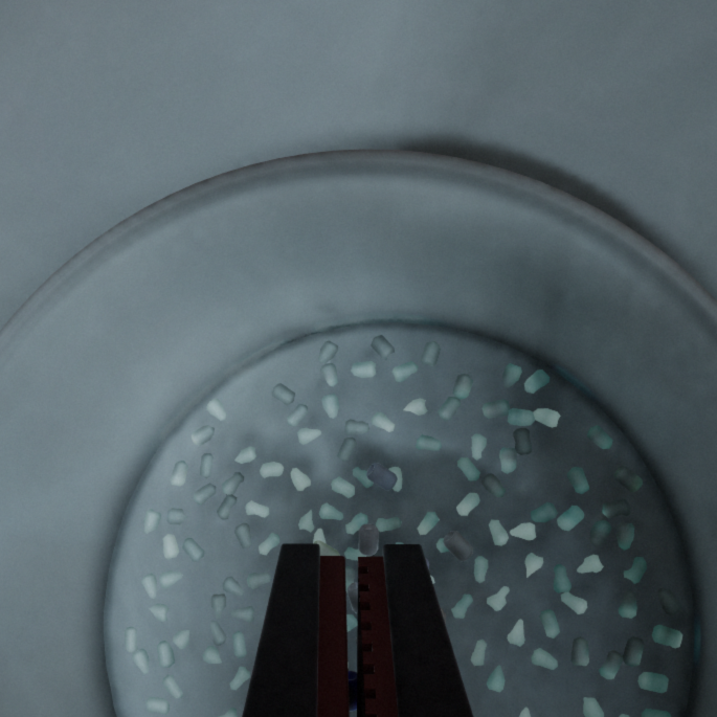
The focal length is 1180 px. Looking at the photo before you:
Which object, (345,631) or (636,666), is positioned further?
(636,666)

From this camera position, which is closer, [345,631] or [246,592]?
[345,631]

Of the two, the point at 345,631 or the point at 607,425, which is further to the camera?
the point at 607,425

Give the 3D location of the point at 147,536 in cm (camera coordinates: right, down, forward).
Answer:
(-3.5, 2.9, 19.3)

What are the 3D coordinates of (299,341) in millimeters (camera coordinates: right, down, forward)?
(-10, -3, 195)

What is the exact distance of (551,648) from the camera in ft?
0.579

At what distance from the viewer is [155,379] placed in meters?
0.189

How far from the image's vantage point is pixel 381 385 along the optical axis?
0.190 meters

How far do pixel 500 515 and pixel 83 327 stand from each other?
2.72 inches

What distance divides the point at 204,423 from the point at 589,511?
0.063m

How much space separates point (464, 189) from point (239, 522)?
66 mm

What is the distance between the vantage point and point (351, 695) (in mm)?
146

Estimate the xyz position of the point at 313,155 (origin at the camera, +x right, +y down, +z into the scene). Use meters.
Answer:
(-0.006, -0.028, 0.162)

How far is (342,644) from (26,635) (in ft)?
0.248

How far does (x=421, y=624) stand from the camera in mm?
125

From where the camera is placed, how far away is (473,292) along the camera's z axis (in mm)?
181

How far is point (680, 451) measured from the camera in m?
0.171

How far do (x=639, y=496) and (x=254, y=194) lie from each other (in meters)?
0.073

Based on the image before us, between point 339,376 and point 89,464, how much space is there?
0.139 ft

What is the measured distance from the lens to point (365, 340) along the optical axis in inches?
7.59

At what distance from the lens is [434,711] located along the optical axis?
0.362ft
